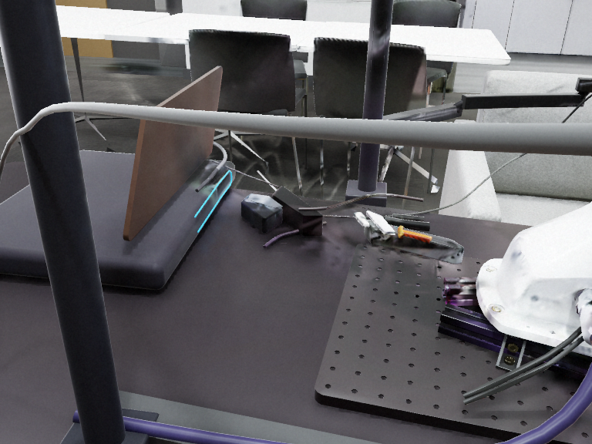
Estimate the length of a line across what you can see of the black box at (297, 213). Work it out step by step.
Actual size: about 4.3 cm
Edge pixels: (289, 225), (305, 202)
Apparent size = sqrt((305 - 289)^2 + (225 - 202)^2) = 28 px
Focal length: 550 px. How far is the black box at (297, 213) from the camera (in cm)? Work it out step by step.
Distance from the camera = focal length * actual size / apparent size = 550 * 4.3 / 28 = 84.5 cm
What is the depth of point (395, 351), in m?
0.577
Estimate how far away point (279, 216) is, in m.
0.842
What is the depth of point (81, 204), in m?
0.359
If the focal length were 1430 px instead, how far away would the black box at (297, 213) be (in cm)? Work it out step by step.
Distance from the camera = focal length * actual size / apparent size = 1430 * 4.3 / 28 = 219.6 cm
